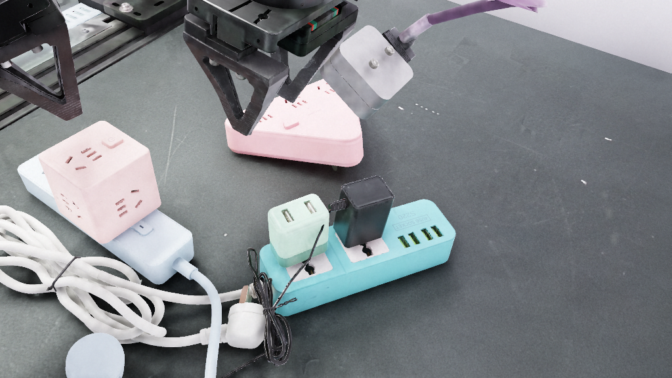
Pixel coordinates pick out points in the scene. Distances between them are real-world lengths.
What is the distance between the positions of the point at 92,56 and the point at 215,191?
0.885ft

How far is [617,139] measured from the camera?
634mm

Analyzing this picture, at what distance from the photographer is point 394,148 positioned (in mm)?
597

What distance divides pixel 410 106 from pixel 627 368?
1.119 ft

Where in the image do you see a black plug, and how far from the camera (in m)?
(369,199), 0.429 m

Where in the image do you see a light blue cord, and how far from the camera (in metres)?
(209,287), 0.430 metres

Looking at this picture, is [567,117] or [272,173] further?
[567,117]

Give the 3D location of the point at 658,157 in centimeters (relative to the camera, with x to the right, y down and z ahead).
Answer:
(34.4, -3.4, 61.8)

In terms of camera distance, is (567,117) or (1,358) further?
(567,117)

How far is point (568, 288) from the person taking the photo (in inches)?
19.09

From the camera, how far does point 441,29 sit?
2.555 ft

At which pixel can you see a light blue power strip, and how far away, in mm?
[155, 249], 448 mm

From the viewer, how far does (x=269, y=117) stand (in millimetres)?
561

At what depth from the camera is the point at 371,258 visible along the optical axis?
0.452m

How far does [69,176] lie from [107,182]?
0.087 ft

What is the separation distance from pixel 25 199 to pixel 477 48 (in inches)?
21.67

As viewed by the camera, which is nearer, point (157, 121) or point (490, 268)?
point (490, 268)

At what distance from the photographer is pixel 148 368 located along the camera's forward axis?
0.408 meters

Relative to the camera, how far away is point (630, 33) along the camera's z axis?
81.1 cm

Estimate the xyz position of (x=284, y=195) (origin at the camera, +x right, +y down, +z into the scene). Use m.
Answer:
(-0.048, 0.006, 0.538)
